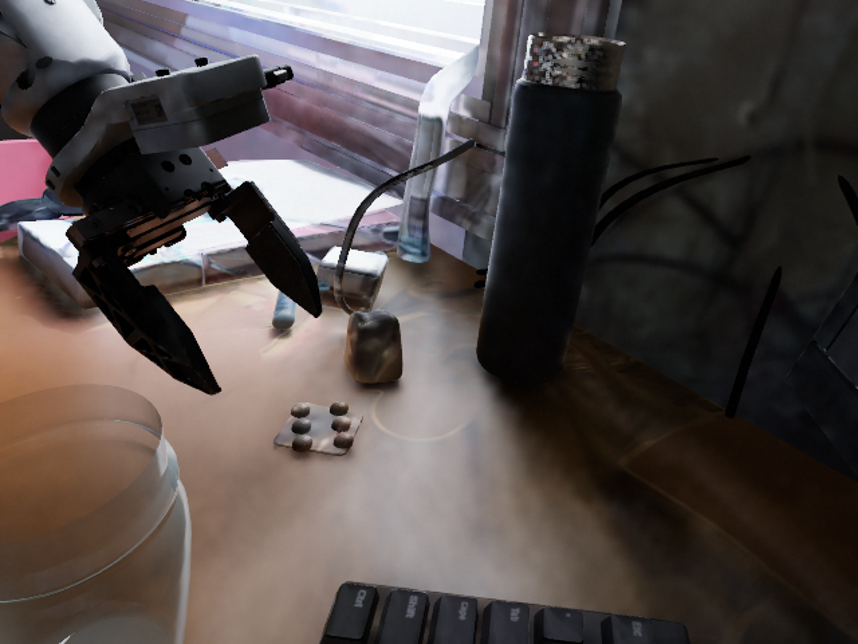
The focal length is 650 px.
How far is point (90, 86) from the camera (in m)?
0.280
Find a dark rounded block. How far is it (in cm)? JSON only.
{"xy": [374, 360], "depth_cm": 40.8}
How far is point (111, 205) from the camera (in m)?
0.280
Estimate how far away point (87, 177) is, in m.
0.283
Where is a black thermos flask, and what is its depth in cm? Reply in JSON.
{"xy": [516, 303], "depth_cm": 39.9}
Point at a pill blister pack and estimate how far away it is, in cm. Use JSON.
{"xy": [337, 431], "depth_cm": 36.4}
